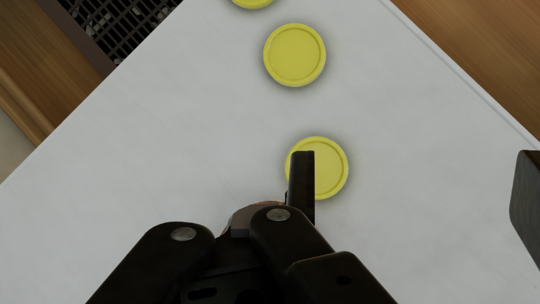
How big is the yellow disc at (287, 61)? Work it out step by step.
Actual span ≈ 3.2 cm
Opposite edges: (272, 77), (317, 32)
Apparent span = √((317 − 272)² + (77 − 32)²) = 64 px
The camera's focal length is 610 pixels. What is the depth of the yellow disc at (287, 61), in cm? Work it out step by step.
Distance = focal length × actual span / apparent span = 610 × 3.2 / 64 = 30.5 cm
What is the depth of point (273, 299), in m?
0.122
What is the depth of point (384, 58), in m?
0.313
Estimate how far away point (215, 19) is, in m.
0.323
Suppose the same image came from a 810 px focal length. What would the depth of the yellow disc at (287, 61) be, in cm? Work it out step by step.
Distance = focal length × actual span / apparent span = 810 × 3.2 / 64 = 40.5 cm
